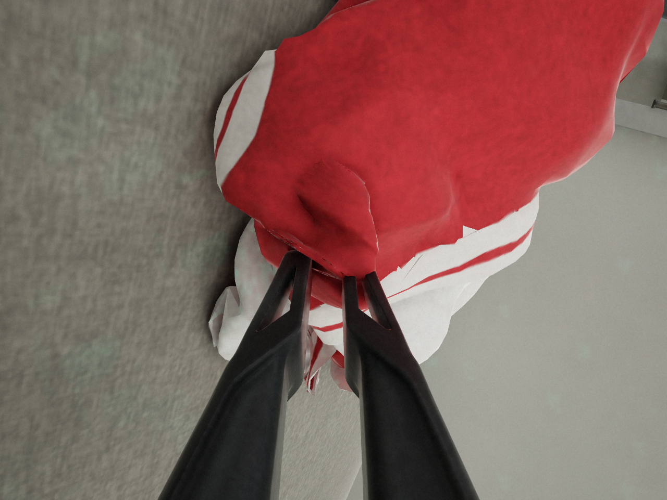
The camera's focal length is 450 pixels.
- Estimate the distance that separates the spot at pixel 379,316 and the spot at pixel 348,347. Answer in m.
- 0.008 m
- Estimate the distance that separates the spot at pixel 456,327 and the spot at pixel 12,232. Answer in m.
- 0.582 m
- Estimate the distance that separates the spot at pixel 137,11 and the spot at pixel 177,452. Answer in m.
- 0.146 m
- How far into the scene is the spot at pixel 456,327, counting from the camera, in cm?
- 61.6 cm
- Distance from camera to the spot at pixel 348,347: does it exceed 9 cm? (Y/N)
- N
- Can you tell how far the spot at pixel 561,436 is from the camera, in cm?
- 54.3 cm
